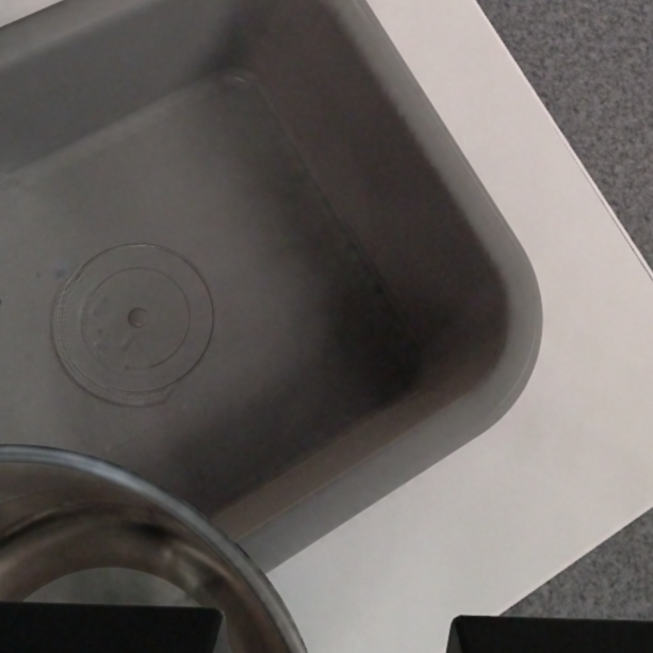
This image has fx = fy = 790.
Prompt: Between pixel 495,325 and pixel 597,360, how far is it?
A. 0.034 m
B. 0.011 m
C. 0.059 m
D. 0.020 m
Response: A. 0.034 m

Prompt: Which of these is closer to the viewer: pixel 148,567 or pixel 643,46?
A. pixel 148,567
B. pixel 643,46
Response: A. pixel 148,567

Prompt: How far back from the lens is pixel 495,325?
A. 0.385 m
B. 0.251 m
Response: B. 0.251 m

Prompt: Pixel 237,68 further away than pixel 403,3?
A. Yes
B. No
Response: A. Yes

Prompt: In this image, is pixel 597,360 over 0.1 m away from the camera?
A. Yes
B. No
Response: A. Yes

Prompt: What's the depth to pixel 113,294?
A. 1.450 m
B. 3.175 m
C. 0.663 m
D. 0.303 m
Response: D. 0.303 m

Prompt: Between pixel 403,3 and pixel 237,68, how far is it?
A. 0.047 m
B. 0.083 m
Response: B. 0.083 m

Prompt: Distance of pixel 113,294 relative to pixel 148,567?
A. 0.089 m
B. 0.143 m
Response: B. 0.143 m

